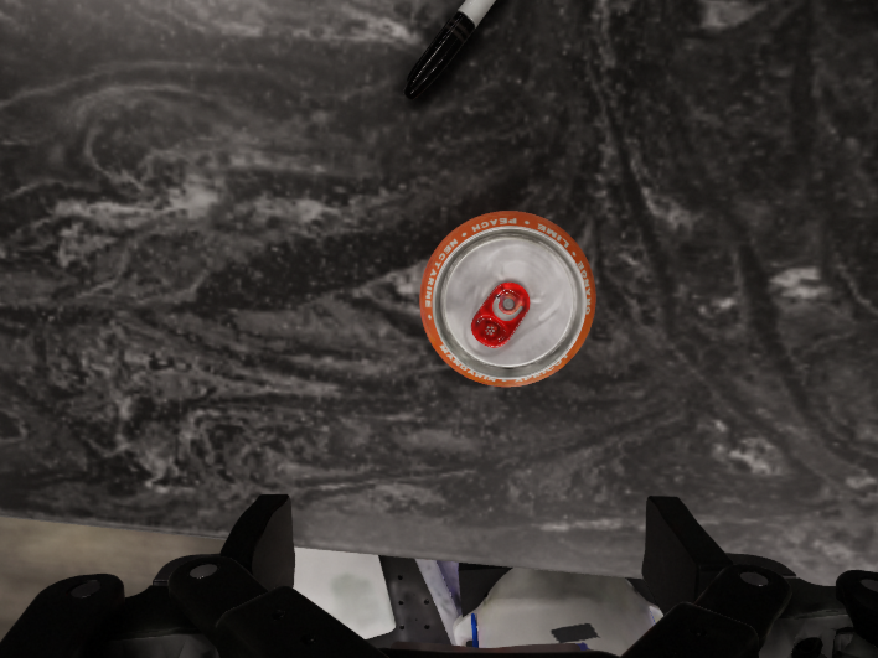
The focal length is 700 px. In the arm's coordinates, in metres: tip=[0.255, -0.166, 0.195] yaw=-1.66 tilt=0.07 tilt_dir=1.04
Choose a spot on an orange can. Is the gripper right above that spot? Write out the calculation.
Orange can: pixel (474, 293)
Spot straight below the gripper: (475, 367)
Gap right in the image ≈ 0.001 m
Gap up in the image ≈ 0.054 m
Image right, in the arm's axes = (cos(yaw), sin(yaw)) = (cos(-1.66), sin(-1.66)) = (-0.089, -0.996)
Image up, in the arm's axes = (-sin(yaw), cos(yaw)) = (0.996, -0.089)
Move = gap right × image right + gap up × image up = 0.001 × (-0.089, -0.996) + 0.054 × (0.996, -0.089) = (0.054, -0.006) m
New position = tip + move = (0.255, -0.166) + (0.054, -0.006) = (0.309, -0.172) m
Length of the move = √(0.054² + (-0.006)²) = 0.054 m
Lined up (within 0.02 m)? 0.054 ≥ 0.02, so no
